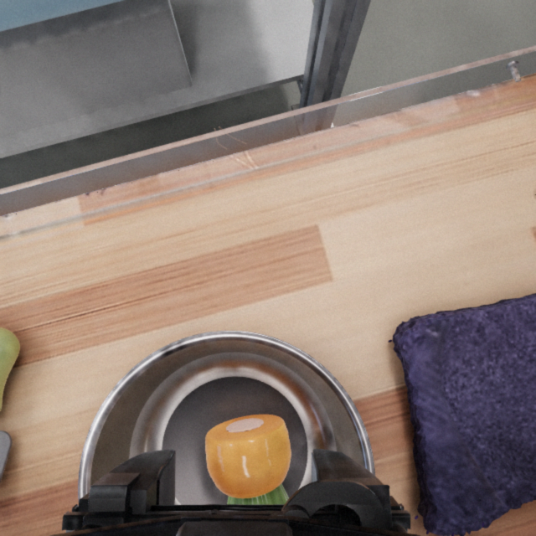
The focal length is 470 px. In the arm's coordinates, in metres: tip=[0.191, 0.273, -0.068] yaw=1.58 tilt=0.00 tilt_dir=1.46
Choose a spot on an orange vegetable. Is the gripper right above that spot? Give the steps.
Orange vegetable: pixel (249, 450)
Spot straight below the gripper: (246, 472)
Error right in the image: about 0.001 m
Error up in the image: about 0.009 m
Image right, in the arm's axes = (cos(yaw), sin(yaw)) = (cos(1.58), sin(1.58)) = (-0.009, 1.000)
Image up, in the arm's axes = (-sin(yaw), cos(yaw)) = (-1.000, -0.009)
Move = error right * image right + error up * image up = 0.001 * (-0.009, 1.000) + 0.009 * (-1.000, -0.009) = (-0.009, 0.001) m
Target = tip + move = (0.191, 0.273) + (-0.009, 0.001) = (0.182, 0.274) m
Distance to move = sqrt((-0.009)^2 + 0.001^2) = 0.009 m
Lined up (within 0.02 m)? 0.009 < 0.02, so yes
